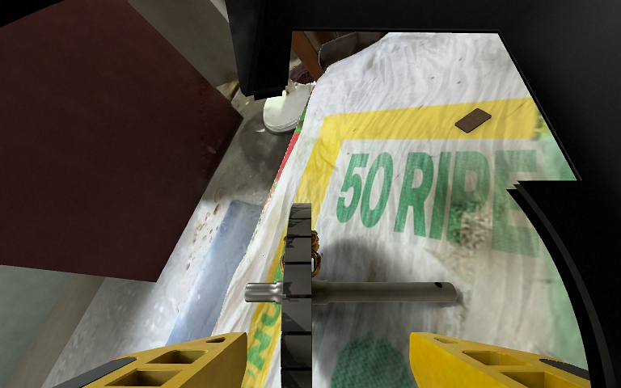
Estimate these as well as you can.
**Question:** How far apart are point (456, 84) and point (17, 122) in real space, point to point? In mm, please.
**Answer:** Close to 997 mm.

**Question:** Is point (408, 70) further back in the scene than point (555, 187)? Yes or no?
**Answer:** Yes.

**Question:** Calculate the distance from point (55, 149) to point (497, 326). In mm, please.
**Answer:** I'd say 1017 mm.

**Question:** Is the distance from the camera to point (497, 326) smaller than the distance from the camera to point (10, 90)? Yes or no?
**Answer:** Yes.

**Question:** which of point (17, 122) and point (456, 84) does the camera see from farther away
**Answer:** The more distant is point (17, 122).

